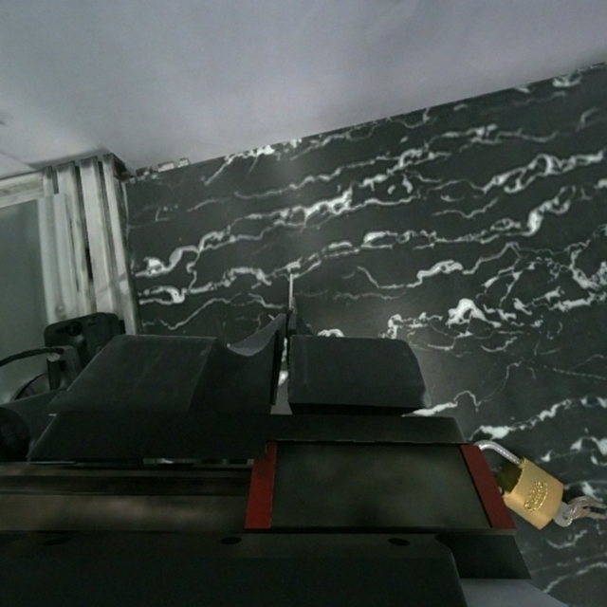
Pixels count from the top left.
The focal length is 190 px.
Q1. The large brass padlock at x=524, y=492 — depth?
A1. 171 millimetres

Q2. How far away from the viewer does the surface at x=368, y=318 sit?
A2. 207 millimetres

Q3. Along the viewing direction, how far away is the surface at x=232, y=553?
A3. 19 millimetres

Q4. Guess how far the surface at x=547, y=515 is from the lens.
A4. 169 millimetres

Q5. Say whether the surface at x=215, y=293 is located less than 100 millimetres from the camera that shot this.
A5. no

